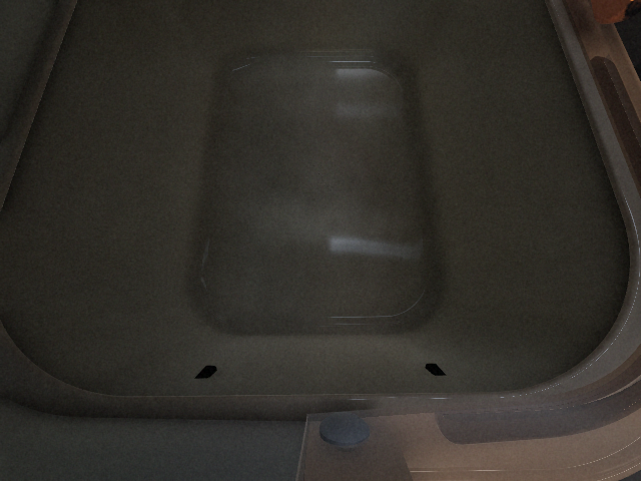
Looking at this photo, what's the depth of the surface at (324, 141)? 23.7 centimeters
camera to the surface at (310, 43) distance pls 25.4 centimeters
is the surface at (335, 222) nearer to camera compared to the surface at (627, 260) no
